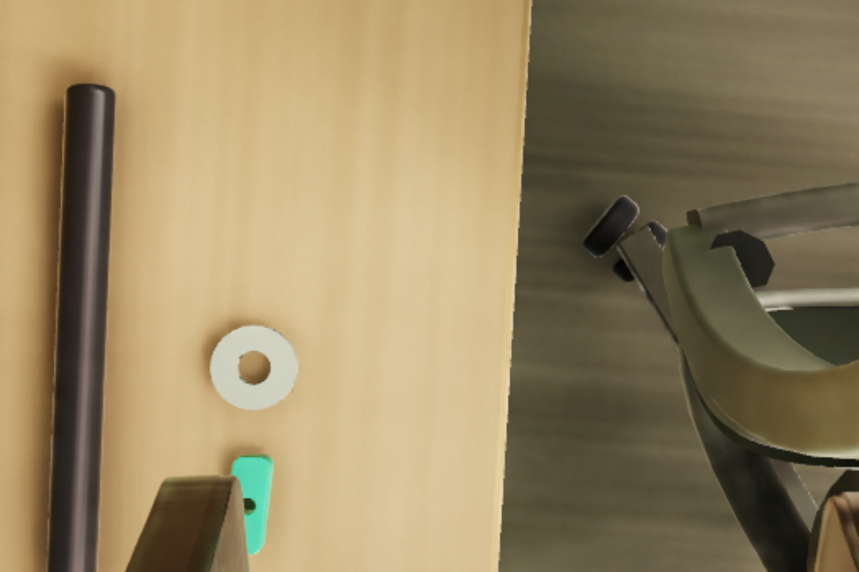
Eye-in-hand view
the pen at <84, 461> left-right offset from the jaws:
left by 101 millimeters
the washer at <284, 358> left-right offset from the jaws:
left by 58 millimeters
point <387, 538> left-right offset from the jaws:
left by 34 millimeters
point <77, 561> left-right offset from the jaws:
left by 103 millimeters
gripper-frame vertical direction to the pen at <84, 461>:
down
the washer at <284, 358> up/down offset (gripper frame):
down by 55 millimeters
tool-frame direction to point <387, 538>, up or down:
down
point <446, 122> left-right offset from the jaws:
left by 20 millimeters
